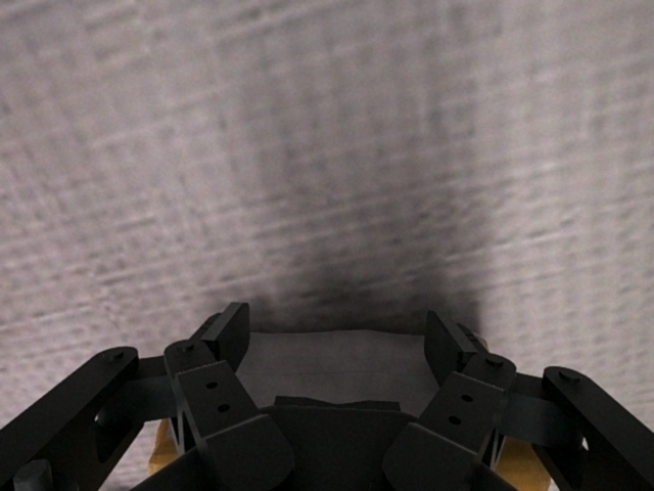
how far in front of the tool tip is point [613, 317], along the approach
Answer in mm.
~19 mm.
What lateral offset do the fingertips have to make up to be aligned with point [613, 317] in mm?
136 mm right.
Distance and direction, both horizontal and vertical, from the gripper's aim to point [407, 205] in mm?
30 mm right; 53 mm up.
